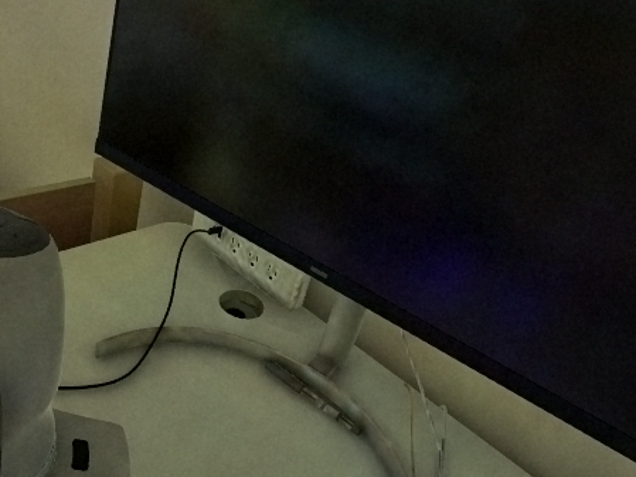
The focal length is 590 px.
Prompt: Is pixel (565,272) nearer to the point the photo was taken from than pixel (186,343)?
Response: yes

Prompt: dist the slim rod located at (302,388) to pixel (353,153)?
Response: 31.7cm

Prompt: Which is further into the scene, pixel (118,222) or the slim rod located at (302,388)?
Response: pixel (118,222)

Prompt: Can you tell how far pixel (129,289) is from the camera?
Response: 78.4cm

Prompt: Depth to pixel (553,173), please.
Response: 44.9cm

Prompt: depth from camera for pixel (353,153)
Response: 51.9cm

Prompt: Work out how far pixel (129,289) is from pixel (565,272).
Response: 54.7cm

Prompt: Compute the norm of the vector from pixel (118,222) to pixel (553,173).
Response: 70.2cm

